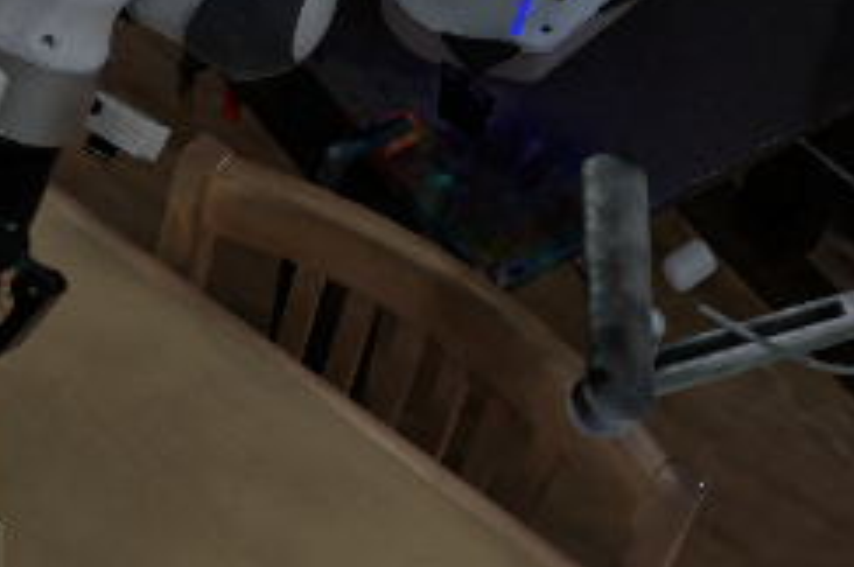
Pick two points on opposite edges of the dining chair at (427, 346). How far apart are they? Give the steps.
Physical size ≈ 46.6 cm
Opposite edges: (178, 166), (685, 532)
Size in pixels = √((685 - 178)² + (532 - 166)²) = 625 px
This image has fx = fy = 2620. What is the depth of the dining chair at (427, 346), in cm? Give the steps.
Depth = focal length · physical size / size in pixels = 2620 · 46.6 / 625 = 195.3 cm
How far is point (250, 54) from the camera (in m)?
1.445
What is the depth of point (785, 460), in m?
2.847
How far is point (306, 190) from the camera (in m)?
1.982
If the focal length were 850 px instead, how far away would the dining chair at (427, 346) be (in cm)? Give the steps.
Depth = focal length · physical size / size in pixels = 850 · 46.6 / 625 = 63.4 cm
